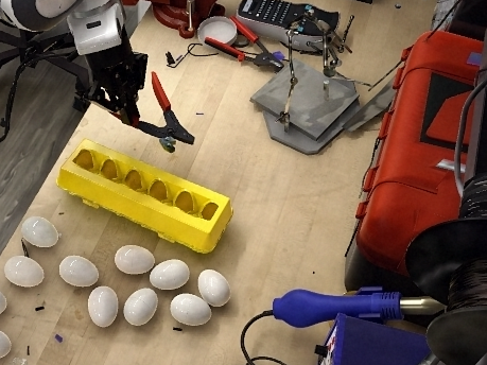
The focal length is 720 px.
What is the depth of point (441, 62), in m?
1.15
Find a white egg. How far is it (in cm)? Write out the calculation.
Location: (140, 302)
Opposite edges: (127, 320), (154, 292)
Size in pixels = √((154 − 127)² + (320 − 292)²) = 39 px
Physical size ≈ 5.9 cm
Depth = focal length × physical size / size in pixels = 720 × 5.9 / 39 = 108.9 cm
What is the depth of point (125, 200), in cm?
115.9
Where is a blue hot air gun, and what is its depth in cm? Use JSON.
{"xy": [318, 308], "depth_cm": 101.8}
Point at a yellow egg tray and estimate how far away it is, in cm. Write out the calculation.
Location: (172, 216)
Opposite edges: (64, 163), (224, 230)
Size in pixels = √((224 − 64)² + (230 − 163)²) = 173 px
Physical size ≈ 28.7 cm
Depth = focal length × physical size / size in pixels = 720 × 28.7 / 173 = 119.4 cm
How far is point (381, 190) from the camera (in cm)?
101.0
